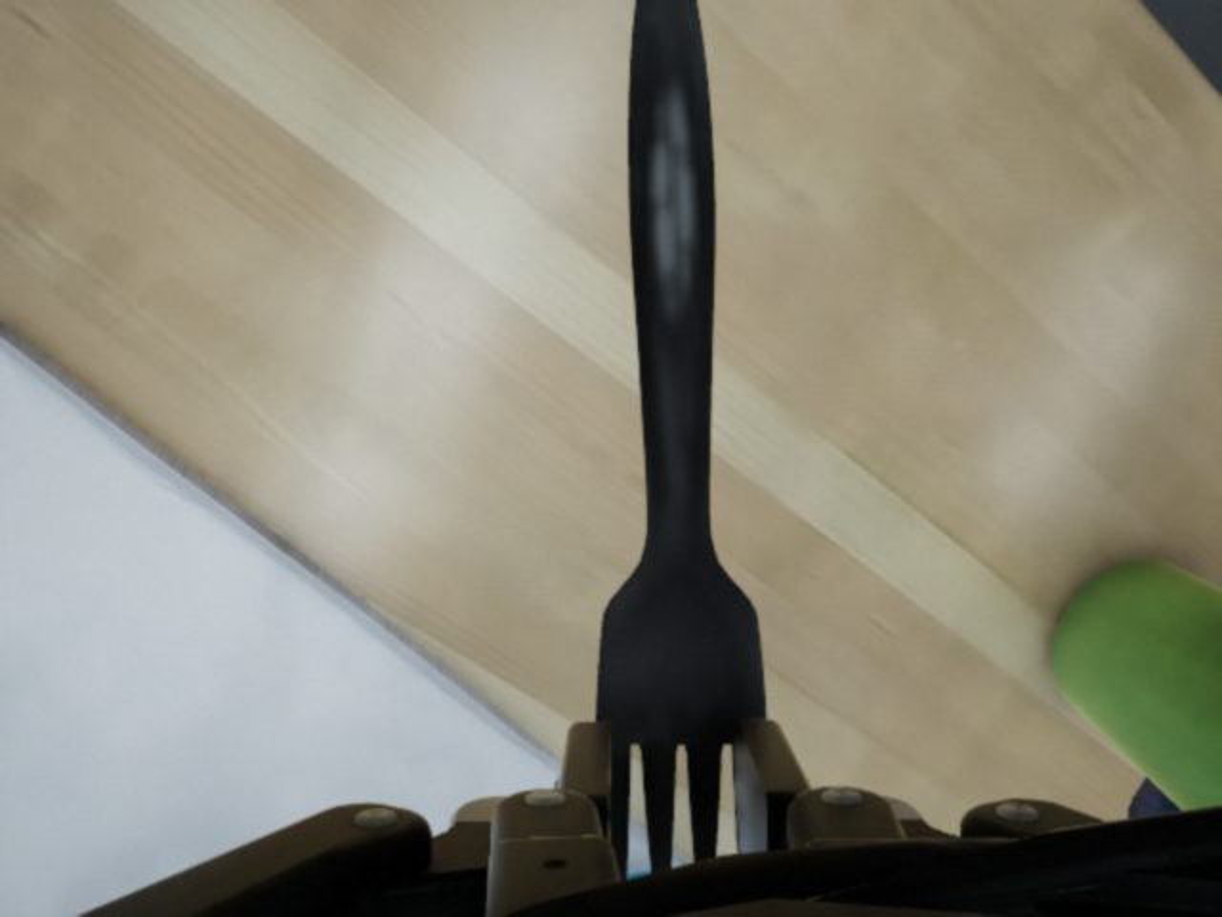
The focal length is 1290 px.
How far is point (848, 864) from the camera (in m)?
0.105
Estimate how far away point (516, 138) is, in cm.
38.3
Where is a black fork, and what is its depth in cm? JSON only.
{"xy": [667, 656], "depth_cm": 19.9}
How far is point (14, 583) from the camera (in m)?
0.381
